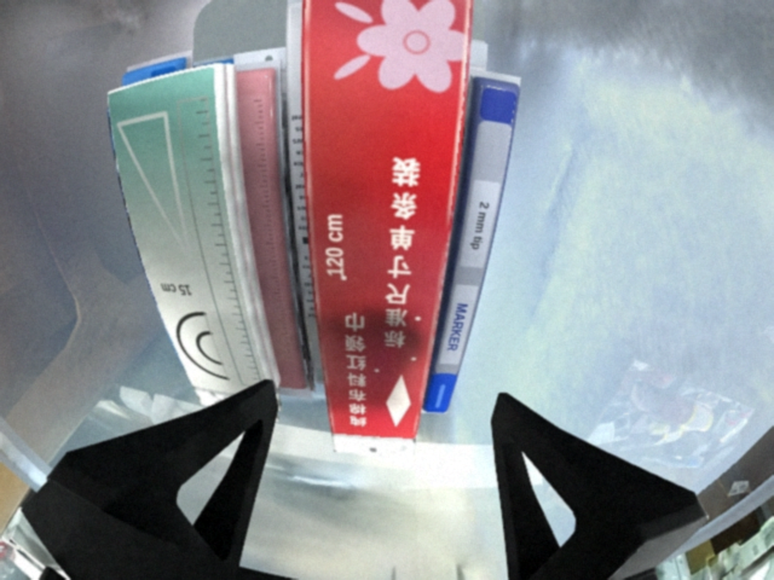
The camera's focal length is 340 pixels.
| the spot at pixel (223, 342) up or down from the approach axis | down |
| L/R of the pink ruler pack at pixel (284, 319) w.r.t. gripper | left |
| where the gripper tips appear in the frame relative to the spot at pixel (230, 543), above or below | above |
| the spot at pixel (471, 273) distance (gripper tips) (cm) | 8.4 |
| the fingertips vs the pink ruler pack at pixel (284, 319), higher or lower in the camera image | lower |
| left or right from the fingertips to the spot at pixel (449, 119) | right |
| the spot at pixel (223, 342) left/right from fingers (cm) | left by 9.6 |
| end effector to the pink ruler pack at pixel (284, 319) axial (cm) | 7.7 |
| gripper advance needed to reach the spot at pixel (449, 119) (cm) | 4.0 |
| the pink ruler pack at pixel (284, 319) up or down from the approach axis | down |
